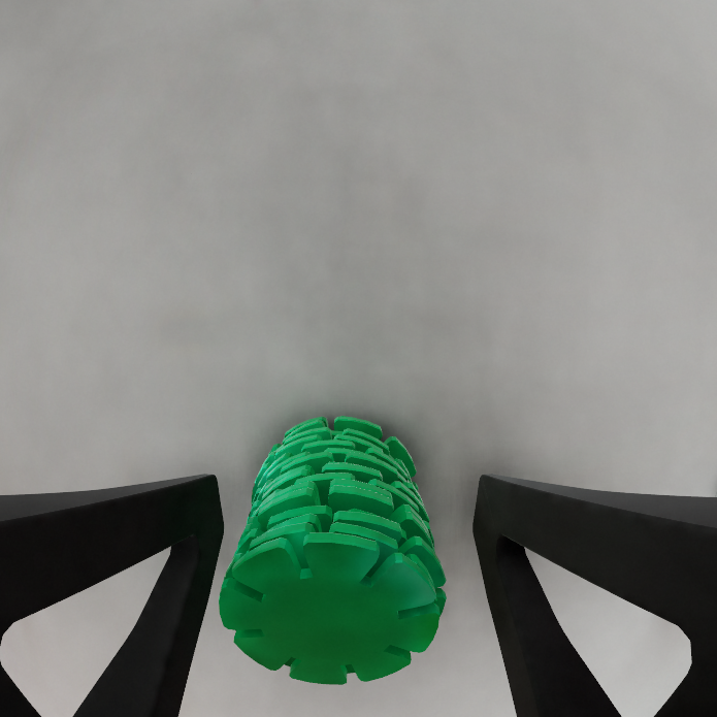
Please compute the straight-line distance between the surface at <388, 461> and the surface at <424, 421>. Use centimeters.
They're about 1.7 centimeters apart.
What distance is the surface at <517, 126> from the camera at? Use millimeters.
I'd estimate 76 millimeters.
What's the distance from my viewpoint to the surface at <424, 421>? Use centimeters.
Roughly 8.9 centimeters.
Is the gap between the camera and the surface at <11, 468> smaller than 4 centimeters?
No
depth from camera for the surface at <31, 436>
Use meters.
The camera is 0.090 meters from the surface at <31, 436>.
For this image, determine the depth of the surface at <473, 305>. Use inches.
About 3.3 inches.
